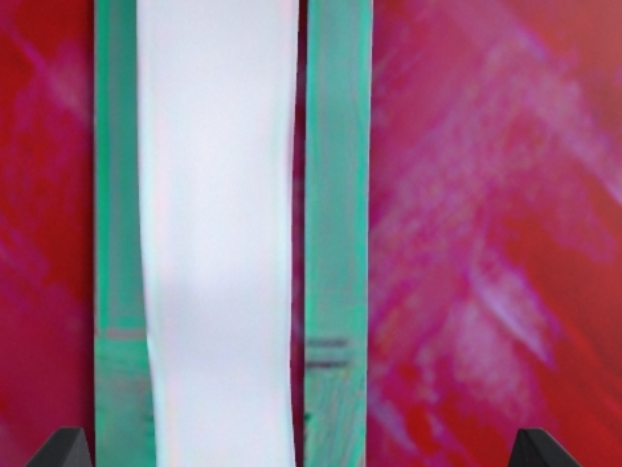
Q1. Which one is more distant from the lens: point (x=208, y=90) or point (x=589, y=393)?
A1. point (x=589, y=393)

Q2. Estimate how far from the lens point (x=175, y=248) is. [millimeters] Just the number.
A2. 93

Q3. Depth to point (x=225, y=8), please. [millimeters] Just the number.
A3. 85

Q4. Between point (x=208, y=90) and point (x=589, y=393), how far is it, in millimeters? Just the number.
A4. 141

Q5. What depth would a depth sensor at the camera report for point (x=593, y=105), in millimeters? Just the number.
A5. 181

